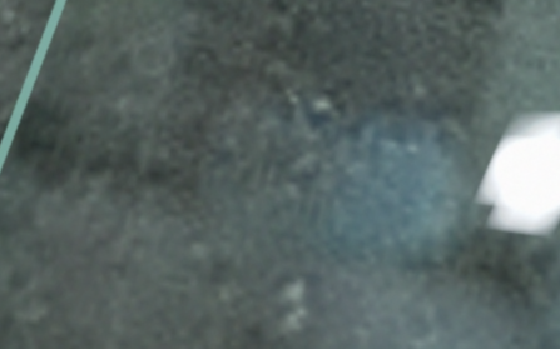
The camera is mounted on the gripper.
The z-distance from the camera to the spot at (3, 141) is 0.132 metres.
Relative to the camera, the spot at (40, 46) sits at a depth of 0.136 metres.
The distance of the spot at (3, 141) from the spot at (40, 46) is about 0.015 metres.
